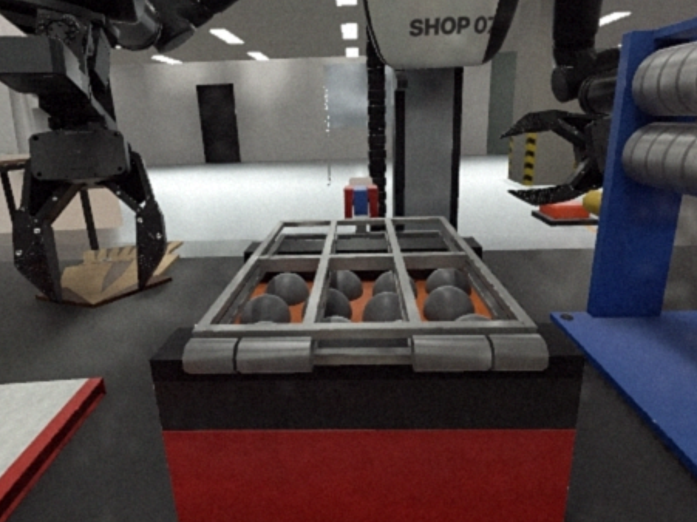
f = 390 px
**For this image, determine the depth of the grill at (283, 348). Say it as you would aloud.**
one hundred twenty-five millimetres

**From where this photo was taken, how far away is the spot at (608, 107)? Say it as you would aloud.**
six hundred sixty-three millimetres

**Compared with the spot at (74, 393), is the spot at (271, 491) closer to the camera? (yes/no)**
yes

**Tell me if the spot at (325, 439) is nearer to the camera than 300 millimetres. (yes/no)**
yes

**What's the z-distance of the spot at (305, 499) from the camera? Say it as you would aloud.**
one hundred sixty-one millimetres

